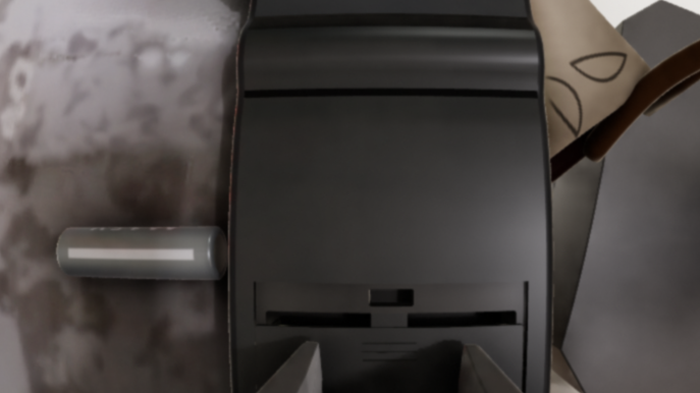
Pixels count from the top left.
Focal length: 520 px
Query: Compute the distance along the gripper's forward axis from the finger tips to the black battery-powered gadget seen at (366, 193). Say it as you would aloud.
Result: twenty-two millimetres
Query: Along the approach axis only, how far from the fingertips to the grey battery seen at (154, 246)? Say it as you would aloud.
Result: twenty-three millimetres
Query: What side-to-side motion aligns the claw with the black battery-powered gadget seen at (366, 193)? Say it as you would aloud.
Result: six millimetres to the left
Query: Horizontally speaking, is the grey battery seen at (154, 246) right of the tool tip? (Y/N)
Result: N
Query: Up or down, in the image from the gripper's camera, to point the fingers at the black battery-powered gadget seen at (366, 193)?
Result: up
